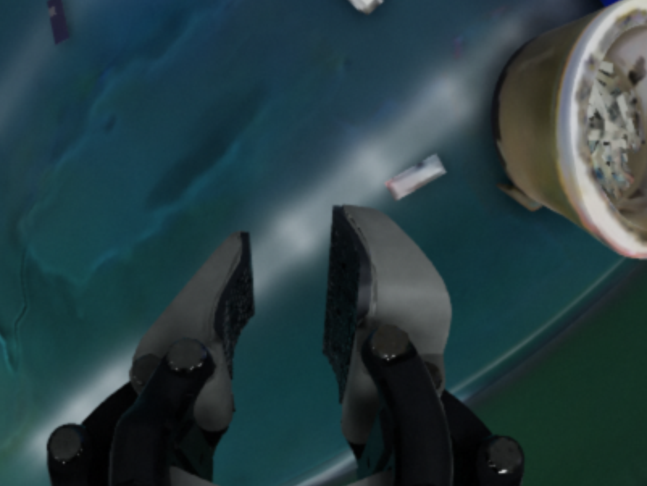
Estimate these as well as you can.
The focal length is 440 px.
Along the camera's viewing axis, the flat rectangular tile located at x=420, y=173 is 24.0 cm out.
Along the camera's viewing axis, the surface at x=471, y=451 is 8.2 cm out.
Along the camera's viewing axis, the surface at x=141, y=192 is 25.8 cm out.
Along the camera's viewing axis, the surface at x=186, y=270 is 27.1 cm out.
